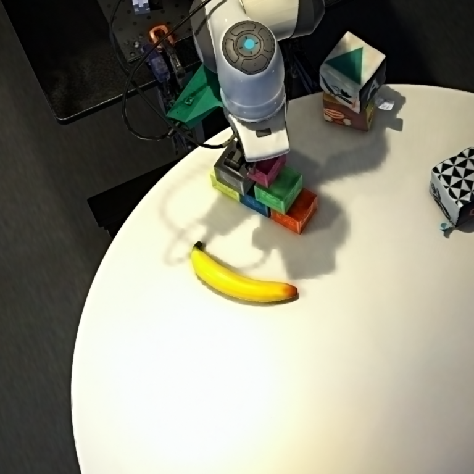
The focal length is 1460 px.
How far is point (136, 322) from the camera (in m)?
2.289
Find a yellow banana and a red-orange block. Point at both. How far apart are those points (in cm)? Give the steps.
Yellow banana: pixel (225, 286), depth: about 226.7 cm
Red-orange block: pixel (299, 221), depth: about 227.8 cm
Difference in the image plane: about 15.2 cm
Depth difference = 227.8 - 226.7 = 1.1 cm
Total distance = sqrt(difference in the image plane^2 + depth difference^2) = sqrt(15.2^2 + 1.1^2) = 15.2 cm
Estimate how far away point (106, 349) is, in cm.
227.5
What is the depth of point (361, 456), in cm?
219.0
